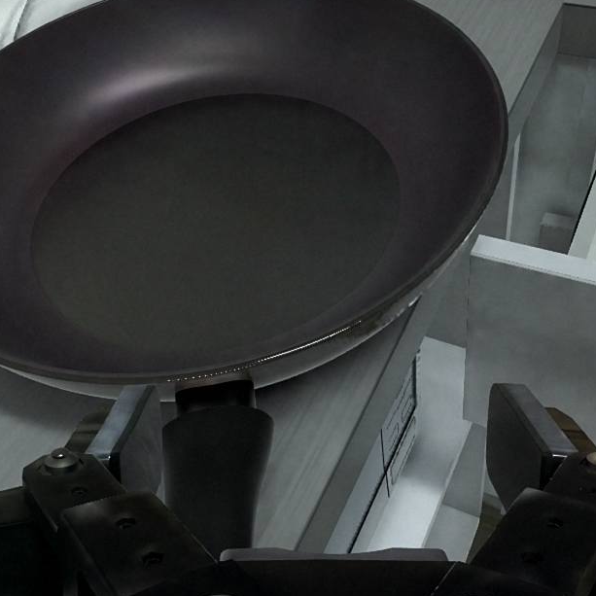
Q1. Tell me the distance between the dark frying pan at pixel column 255, row 182 and pixel column 82, row 169. Measure in inches. Roughly is fine.
A1. around 4 inches

Q2. Tell me the distance between pixel column 359, row 185 and pixel column 441, row 491. Measure in inches. Roughly is fine.
A2. around 17 inches

Q3. Tell me the distance between pixel column 479, row 411 and pixel column 234, row 30. Measure in inches. Roughly is fine.
A3. around 12 inches

